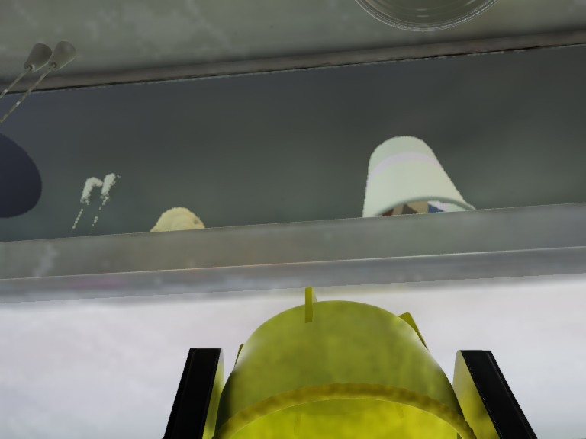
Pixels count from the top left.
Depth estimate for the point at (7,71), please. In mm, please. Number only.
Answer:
433
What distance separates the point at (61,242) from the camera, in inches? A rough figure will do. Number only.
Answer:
10
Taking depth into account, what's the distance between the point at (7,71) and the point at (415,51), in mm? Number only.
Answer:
307
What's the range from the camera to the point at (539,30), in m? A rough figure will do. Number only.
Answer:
0.40
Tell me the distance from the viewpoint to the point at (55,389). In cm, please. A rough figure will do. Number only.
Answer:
20
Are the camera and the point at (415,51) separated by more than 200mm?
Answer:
Yep.
